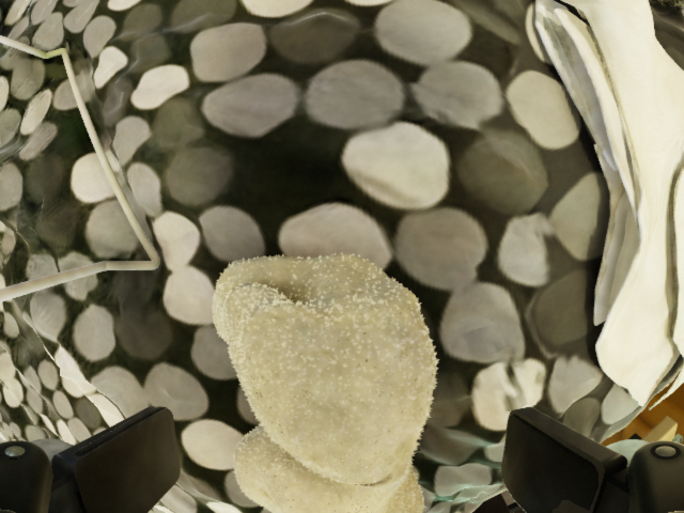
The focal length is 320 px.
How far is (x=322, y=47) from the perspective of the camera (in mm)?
156

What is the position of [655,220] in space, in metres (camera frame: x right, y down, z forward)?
(0.192, -0.022, 0.127)

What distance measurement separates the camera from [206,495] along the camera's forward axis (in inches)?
6.50

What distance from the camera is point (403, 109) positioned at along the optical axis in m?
0.15

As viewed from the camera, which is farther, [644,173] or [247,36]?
[247,36]

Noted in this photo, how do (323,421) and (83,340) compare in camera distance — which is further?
(83,340)

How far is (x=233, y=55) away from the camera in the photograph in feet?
0.54

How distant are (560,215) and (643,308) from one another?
4.61 inches

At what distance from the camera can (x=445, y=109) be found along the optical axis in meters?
0.15

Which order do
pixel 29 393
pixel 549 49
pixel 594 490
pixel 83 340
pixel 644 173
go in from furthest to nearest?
pixel 29 393 → pixel 83 340 → pixel 549 49 → pixel 644 173 → pixel 594 490

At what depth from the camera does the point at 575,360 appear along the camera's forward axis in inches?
6.94

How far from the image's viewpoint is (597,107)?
13.6cm

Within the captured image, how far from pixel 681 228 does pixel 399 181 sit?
221mm

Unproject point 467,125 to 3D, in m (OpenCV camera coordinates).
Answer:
(0.066, -0.069, 0.149)

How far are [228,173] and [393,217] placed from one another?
94 mm

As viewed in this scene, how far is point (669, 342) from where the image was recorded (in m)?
0.16

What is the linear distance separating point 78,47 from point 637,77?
425 mm
